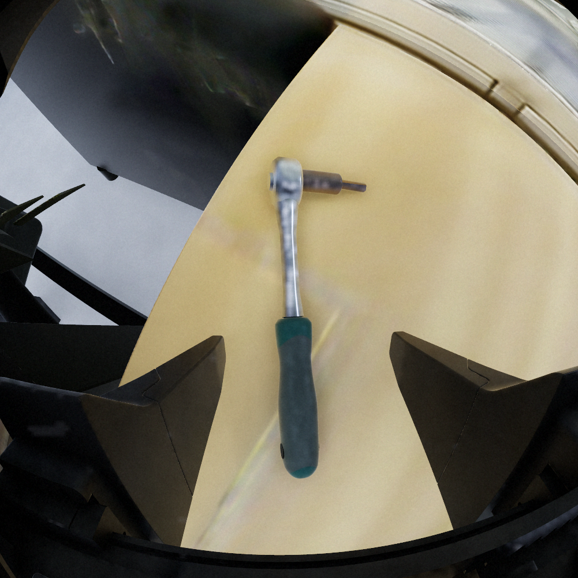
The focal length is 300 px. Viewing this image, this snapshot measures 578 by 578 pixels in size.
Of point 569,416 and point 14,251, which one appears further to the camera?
point 14,251

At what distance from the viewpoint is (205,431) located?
84 millimetres

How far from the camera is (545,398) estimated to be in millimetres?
39

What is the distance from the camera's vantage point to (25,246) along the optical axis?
40.1 centimetres

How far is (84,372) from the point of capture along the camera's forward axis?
24.1cm

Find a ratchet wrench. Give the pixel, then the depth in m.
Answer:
[293, 422], 0.126 m

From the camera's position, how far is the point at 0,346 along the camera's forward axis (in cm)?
16.7

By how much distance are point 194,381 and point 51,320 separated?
1.249 feet

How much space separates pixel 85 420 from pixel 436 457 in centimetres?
8.9

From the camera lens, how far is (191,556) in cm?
3.4

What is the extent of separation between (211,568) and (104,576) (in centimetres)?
2.4

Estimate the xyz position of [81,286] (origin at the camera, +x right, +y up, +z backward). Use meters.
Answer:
(-0.655, 0.010, -0.807)

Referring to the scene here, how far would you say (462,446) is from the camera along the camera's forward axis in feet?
0.20

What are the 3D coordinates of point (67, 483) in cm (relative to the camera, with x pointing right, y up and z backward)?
(-3.7, -3.2, -3.3)

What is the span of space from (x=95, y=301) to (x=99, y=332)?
54.3 centimetres

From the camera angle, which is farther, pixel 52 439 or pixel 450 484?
pixel 450 484

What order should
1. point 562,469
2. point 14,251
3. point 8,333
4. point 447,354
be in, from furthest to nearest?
1. point 14,251
2. point 8,333
3. point 447,354
4. point 562,469

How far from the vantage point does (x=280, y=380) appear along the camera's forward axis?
0.439ft
